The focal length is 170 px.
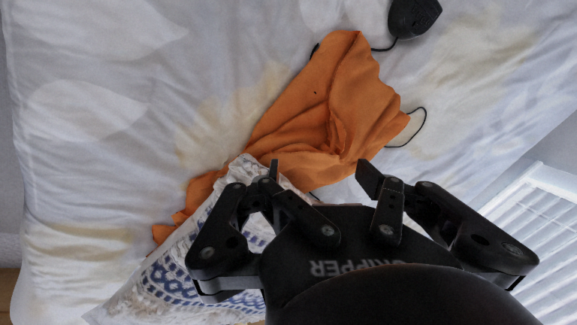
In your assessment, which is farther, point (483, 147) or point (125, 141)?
point (483, 147)

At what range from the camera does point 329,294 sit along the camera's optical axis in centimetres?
3.8

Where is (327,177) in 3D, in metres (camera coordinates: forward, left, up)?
(0.396, -0.091, -0.036)

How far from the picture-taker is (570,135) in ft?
3.05

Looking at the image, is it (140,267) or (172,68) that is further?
(140,267)

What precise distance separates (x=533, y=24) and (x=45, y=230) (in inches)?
49.31

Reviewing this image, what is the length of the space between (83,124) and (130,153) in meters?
0.07

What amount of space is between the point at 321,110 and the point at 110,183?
457mm

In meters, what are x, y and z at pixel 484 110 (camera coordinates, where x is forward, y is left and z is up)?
(0.559, -0.653, 0.174)

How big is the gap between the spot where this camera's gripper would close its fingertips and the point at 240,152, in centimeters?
25.4

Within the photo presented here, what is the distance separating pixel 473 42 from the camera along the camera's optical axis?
1.359 ft

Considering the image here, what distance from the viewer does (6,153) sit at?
2.608ft

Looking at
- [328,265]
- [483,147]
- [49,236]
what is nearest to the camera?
[328,265]

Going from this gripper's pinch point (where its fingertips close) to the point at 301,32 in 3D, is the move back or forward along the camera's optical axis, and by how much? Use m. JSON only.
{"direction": "forward", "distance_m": 0.125}

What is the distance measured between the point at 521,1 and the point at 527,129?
1.770ft

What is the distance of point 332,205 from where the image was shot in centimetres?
9.9

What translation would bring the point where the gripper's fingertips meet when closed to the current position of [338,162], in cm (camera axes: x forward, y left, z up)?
(16.8, -7.3, 0.0)

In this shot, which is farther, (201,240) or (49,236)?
(49,236)

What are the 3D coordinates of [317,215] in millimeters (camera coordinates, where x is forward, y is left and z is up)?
(80, -14, -25)

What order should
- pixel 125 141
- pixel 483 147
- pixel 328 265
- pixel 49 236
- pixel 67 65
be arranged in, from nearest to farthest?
pixel 328 265 < pixel 67 65 < pixel 125 141 < pixel 49 236 < pixel 483 147

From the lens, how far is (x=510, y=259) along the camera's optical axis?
66mm

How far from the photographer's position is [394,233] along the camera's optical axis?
71mm

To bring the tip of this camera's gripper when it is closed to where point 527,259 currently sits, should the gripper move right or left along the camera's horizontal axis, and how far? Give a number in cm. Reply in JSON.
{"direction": "right", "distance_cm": 6.4}

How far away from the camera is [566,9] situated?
44.1 cm

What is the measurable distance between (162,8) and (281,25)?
0.571 feet

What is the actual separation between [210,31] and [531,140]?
1.21 meters

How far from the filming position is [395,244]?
0.226 ft
